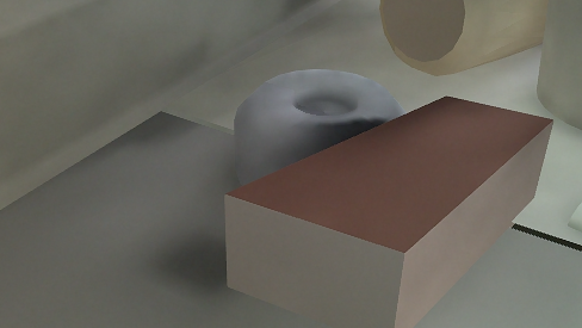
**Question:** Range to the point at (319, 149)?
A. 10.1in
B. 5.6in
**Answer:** A

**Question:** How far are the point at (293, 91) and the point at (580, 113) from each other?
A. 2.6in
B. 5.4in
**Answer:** B

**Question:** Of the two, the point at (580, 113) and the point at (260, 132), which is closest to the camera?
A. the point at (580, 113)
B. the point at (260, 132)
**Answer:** B

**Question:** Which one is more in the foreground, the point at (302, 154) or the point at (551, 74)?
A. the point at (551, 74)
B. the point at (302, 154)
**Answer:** B

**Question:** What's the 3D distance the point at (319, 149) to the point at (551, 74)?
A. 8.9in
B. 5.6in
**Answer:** B

